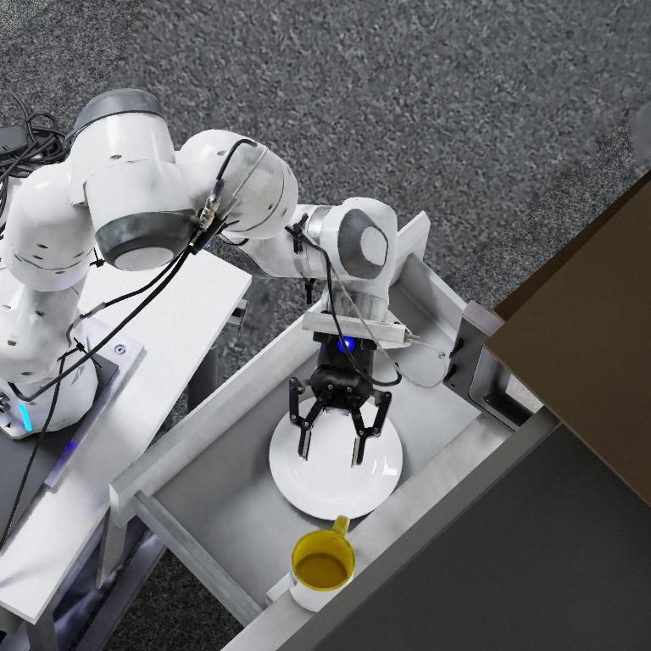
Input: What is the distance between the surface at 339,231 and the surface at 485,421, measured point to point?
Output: 0.37 m.
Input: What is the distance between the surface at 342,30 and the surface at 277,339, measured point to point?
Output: 1.28 m.
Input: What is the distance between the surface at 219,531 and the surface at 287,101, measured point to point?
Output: 1.26 m.
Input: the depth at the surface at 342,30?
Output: 4.64 m.
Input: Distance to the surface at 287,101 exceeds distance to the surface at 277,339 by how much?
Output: 1.08 m.
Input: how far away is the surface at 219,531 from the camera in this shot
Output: 3.53 m.
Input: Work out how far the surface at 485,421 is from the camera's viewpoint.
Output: 3.40 m.
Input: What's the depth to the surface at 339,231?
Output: 3.21 m.
